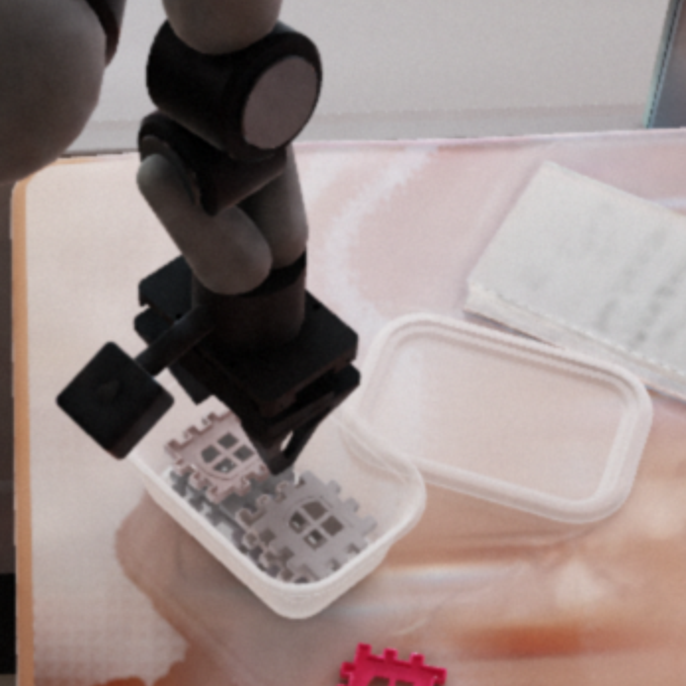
**Question:** I need the actual distance from the spot at pixel 184,277 to the clear plastic lid at 443,394, not the on-screen one. I need it in feet. Tell me briefly.
**Answer:** Just about 0.7 ft.

**Question:** At what distance from the camera does the white paper booklet at 562,250 appear, in feet? Answer in a sentence.
**Answer:** It's roughly 4.8 ft from the lens.

**Question:** Report the depth value at the spot at pixel 184,277. I need it in feet. Tell me briefly.
**Answer:** 4.2 ft from the camera.

**Question:** In the actual world, the spot at pixel 554,275 is how far from the spot at pixel 234,137, in feet? Answer in a sentence.
**Answer:** I get 1.2 ft.

**Question:** What's farther from the viewpoint: the clear plastic lid at 443,394 or the spot at pixel 234,137? Answer in a sentence.
**Answer:** The farther one is the clear plastic lid at 443,394.

